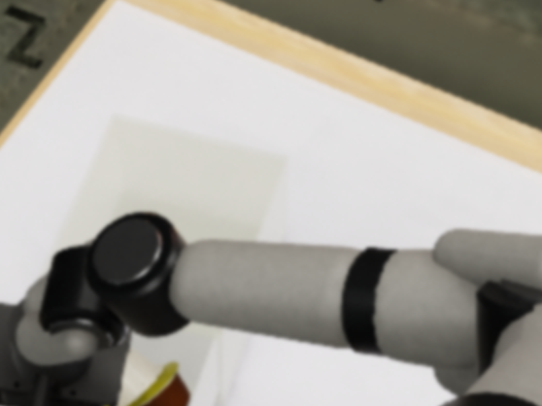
Given the green-lidded pod @ (174, 394) and the surface at (363, 143), return the one farther from the camera. Return JSON. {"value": "surface at (363, 143)"}
Quick one: how much further out is the surface at (248, 81) than the surface at (97, 312), in feet? Return JSON. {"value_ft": 1.6}
I want to know how far the surface at (29, 275) is from the camera. Measure in feet. Return JSON. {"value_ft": 4.5}
How far into the scene is the surface at (297, 165), counting from the camera, in feet? Return JSON. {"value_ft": 4.7}
